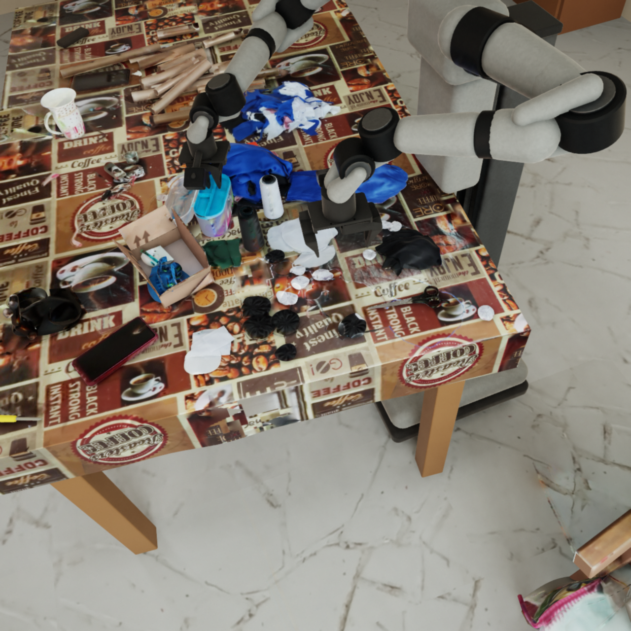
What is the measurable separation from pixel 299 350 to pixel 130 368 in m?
0.33

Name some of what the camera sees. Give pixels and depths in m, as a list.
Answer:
- black handled scissors [413,299]: 1.178 m
- cardboard tube [114,59]: 1.807 m
- open brown cardboard box [145,231]: 1.276 m
- black accessory [47,311]: 1.200 m

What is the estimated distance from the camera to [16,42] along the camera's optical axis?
77.09 inches

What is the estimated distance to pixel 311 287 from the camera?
4.032ft

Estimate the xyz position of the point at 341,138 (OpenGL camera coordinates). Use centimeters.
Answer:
(6.8, 45.6, -151.6)

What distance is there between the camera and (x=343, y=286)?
122.5 cm

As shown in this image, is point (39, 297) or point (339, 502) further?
point (339, 502)

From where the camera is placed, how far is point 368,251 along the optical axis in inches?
49.86

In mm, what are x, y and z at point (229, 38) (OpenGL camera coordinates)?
(-270, 870, -1842)

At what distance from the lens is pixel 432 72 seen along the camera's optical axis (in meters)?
1.17

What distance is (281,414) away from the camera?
3.816ft

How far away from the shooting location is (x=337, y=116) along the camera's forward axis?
1.58m

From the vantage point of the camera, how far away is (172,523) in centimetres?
183.3

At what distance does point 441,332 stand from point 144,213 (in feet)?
2.49

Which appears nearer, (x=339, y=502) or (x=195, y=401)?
(x=195, y=401)

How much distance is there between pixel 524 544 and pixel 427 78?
1.32 metres

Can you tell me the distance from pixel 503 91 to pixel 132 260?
832mm

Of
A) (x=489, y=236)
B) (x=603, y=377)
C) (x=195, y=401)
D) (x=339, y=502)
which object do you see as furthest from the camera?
(x=603, y=377)
